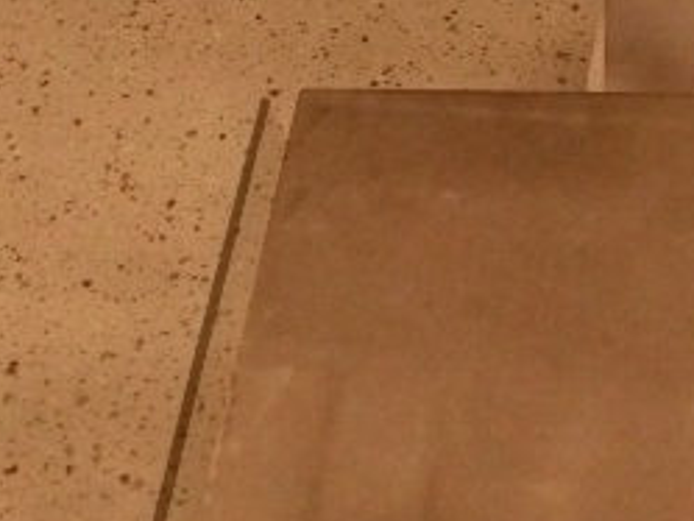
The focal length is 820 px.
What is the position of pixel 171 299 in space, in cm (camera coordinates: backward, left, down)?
(-132.0, 26.1, 5.5)

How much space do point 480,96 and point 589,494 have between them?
0.156 m

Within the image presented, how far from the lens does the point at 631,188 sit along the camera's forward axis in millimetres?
288

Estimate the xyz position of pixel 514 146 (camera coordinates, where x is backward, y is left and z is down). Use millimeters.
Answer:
(-306, -66, -44)

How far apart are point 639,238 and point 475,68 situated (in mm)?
1190

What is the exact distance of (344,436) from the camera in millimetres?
269

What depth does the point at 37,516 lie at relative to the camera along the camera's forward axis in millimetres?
1207

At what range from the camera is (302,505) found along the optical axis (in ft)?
0.861

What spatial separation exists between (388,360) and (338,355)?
1.7 centimetres

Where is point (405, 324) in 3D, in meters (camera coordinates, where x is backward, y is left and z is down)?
(-0.282, -0.022, 0.021)

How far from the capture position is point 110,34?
1.616 metres

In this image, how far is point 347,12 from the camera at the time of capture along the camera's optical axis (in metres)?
1.531

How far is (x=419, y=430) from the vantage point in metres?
0.265

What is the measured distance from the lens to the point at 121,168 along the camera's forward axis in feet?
4.783

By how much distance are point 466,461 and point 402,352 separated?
0.042m

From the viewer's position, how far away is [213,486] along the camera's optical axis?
10.68 inches
